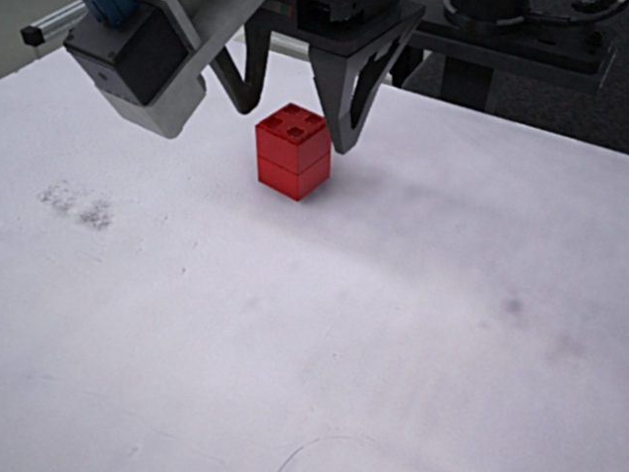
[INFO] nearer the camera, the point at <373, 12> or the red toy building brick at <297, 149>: point at <373, 12>
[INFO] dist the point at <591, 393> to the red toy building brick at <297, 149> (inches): 7.3
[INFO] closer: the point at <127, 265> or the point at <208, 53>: point at <208, 53>
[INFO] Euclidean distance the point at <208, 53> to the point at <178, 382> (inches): 5.4
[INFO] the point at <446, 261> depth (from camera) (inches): 12.9
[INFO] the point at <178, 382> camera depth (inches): 10.8
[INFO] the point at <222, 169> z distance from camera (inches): 15.1
